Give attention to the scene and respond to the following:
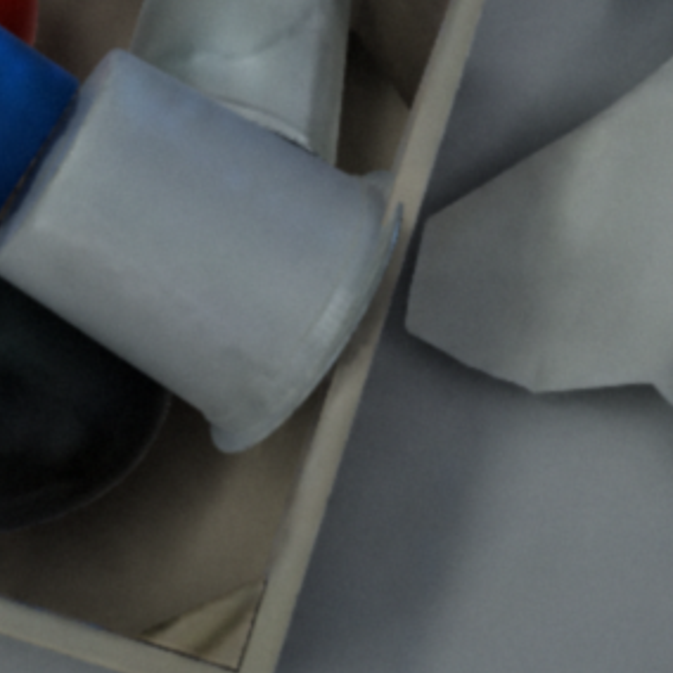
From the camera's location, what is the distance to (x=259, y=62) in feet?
0.743

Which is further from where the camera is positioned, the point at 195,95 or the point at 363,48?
the point at 363,48

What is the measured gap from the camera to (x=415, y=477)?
25.8cm

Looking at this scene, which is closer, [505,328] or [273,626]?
[273,626]

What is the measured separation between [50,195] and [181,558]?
0.086 meters

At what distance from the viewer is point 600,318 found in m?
0.254

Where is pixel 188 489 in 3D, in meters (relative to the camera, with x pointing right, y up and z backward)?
(-0.027, -0.028, -0.250)

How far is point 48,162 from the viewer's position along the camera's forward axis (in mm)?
199

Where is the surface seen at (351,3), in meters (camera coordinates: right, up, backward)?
(0.003, 0.062, -0.262)

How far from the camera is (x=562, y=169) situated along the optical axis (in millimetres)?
259

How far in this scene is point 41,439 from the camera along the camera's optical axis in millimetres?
206

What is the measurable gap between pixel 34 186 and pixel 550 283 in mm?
103

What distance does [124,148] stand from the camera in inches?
7.34

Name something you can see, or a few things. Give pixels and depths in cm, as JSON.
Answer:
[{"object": "white cylinder", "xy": [287, 280], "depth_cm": 19.3}]

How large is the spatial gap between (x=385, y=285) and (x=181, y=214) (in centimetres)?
3.2

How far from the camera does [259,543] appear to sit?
249 millimetres

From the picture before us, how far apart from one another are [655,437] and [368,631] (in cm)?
6.5

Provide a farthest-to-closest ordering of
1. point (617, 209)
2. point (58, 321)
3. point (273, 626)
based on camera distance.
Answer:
point (617, 209), point (58, 321), point (273, 626)
